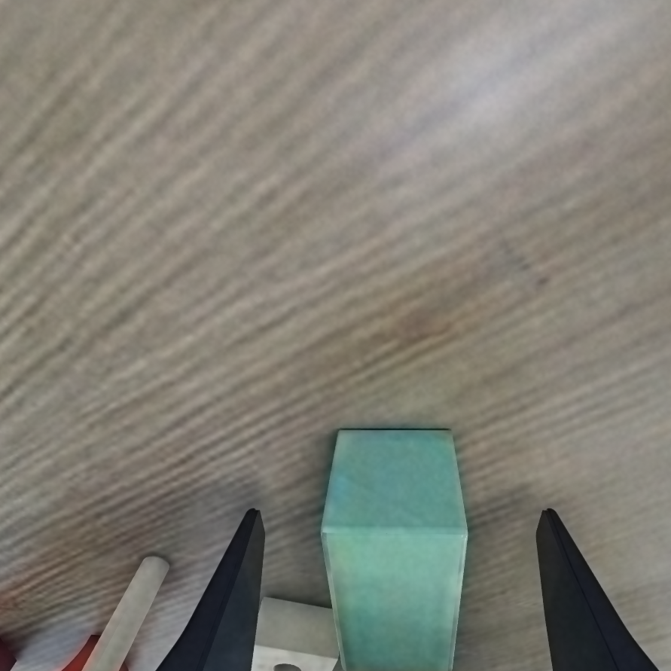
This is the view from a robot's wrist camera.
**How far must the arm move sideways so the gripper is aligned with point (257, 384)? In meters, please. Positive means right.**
-0.036

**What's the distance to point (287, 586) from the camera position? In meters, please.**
0.139

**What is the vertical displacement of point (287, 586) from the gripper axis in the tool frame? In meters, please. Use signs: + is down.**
0.052

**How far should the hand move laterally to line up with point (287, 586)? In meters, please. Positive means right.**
-0.039

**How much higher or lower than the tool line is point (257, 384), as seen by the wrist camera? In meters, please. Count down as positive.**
-0.037

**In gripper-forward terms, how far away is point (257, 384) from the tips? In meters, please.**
0.011

